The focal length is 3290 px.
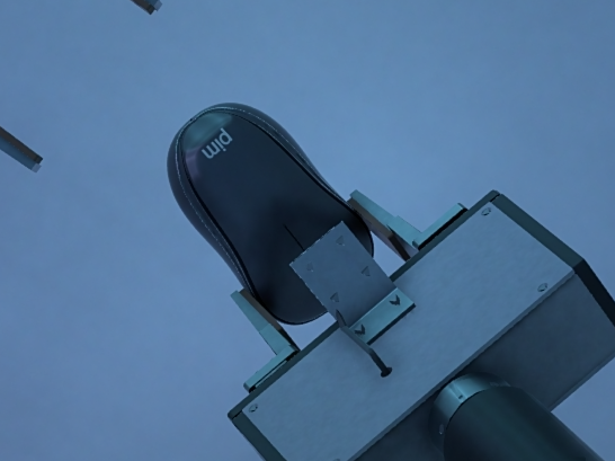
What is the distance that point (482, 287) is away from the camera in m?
1.276

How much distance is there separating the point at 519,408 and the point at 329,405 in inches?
3.71

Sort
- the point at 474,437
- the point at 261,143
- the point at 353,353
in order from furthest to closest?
the point at 261,143 → the point at 353,353 → the point at 474,437

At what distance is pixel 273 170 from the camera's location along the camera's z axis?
1375 millimetres

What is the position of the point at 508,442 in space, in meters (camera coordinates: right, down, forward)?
(0.073, 0.077, 1.196)

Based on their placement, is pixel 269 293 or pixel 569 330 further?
pixel 269 293

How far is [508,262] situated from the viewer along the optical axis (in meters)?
1.279

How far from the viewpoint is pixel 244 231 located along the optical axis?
137.6 cm

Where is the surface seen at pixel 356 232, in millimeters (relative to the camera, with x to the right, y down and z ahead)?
(21, 1, 1397)

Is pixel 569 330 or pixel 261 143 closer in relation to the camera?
pixel 569 330

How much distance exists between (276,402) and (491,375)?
96 mm

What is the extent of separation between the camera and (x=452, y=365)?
1.250 meters

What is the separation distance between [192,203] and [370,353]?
0.149m

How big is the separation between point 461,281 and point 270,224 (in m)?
0.119

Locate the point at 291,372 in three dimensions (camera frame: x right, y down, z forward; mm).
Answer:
(-6, 56, 1308)

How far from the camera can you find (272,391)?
1.306 meters

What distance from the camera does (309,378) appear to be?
1.298m

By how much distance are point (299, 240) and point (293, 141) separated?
1.70 inches

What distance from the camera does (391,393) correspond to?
1259mm

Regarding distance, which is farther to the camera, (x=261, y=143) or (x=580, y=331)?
(x=261, y=143)

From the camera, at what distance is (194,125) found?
4.539 ft

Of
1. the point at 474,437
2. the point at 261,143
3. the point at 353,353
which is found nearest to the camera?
the point at 474,437

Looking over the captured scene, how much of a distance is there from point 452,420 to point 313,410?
0.073 m
